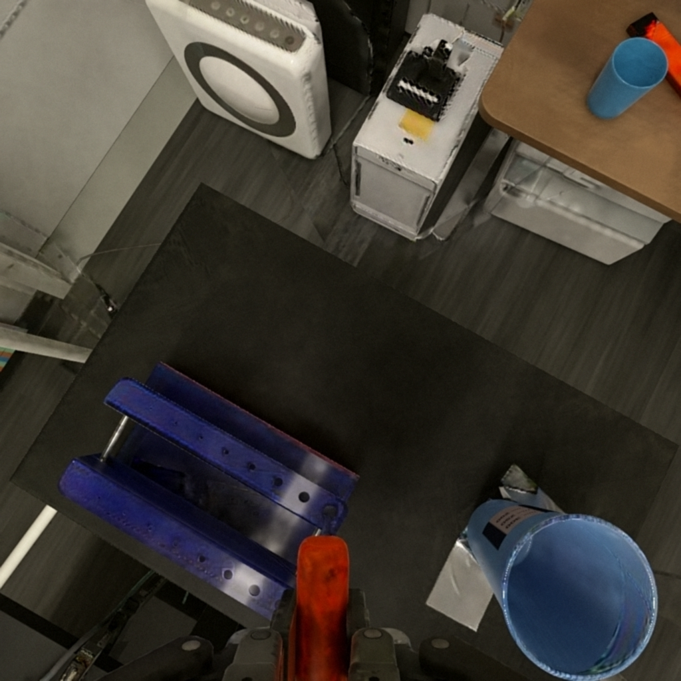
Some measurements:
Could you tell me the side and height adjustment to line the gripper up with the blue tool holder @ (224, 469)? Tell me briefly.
Shift it 75 millimeters left and 35 millimeters up.

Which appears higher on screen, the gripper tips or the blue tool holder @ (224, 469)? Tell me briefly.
In the picture, the blue tool holder @ (224, 469) appears higher than the gripper tips.

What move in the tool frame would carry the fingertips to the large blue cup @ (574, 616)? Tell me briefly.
Shift 164 millimeters right, 60 millimeters down and 150 millimeters forward.

